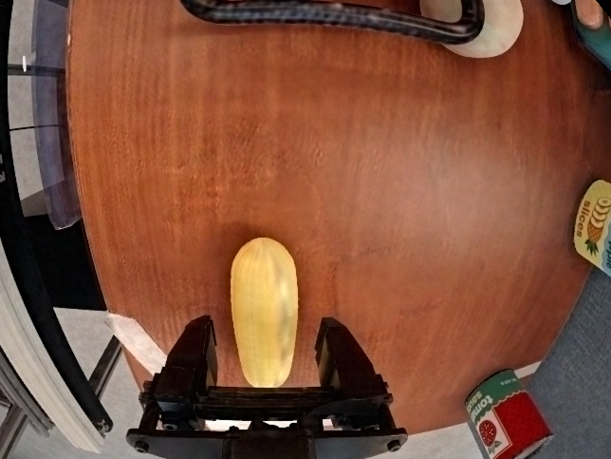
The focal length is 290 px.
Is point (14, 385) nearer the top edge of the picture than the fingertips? No.
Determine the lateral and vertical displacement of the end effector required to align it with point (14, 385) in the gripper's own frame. 27.5 centimetres to the left, 11.5 centimetres down.
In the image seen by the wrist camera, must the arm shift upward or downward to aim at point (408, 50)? Up.
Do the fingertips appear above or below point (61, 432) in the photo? Above.
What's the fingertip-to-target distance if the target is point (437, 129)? 12.7 centimetres.
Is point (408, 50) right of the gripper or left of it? Right.
